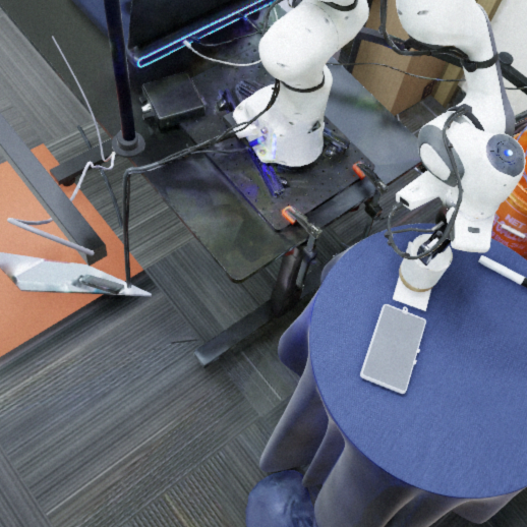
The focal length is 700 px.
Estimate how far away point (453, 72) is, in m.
2.667
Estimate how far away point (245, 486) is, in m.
1.956
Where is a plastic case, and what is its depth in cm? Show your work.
Position in the image: (406, 334)
Edge pixels: (371, 339), (417, 355)
Size in the image = sqrt((417 - 371)^2 + (355 - 339)^2) = 49 px
Real size: about 9.7 cm
Depth = focal length * real size / size in the image = 700 * 9.7 / 49 = 138.6 cm
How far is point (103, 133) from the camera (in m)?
2.473
